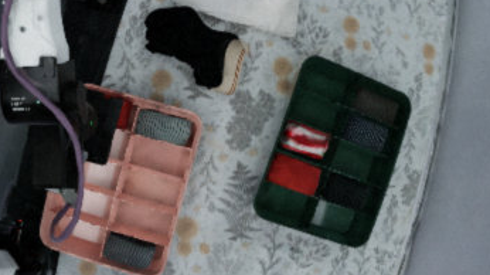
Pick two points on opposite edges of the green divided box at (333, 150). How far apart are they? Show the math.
Real span ≈ 31.8 cm
Edge pixels: (305, 232), (361, 73)
Span in the image = √((361 − 305)² + (232 − 73)²) = 169 px
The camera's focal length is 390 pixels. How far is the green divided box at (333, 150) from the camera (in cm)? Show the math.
Distance = focal length × real span ÷ span in the image = 390 × 31.8 ÷ 169 = 73.4 cm
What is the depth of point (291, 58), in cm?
77.0
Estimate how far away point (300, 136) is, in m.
0.702
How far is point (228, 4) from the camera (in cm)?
75.2
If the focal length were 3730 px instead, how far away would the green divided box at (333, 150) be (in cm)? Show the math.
Distance = focal length × real span ÷ span in the image = 3730 × 31.8 ÷ 169 = 701.9 cm
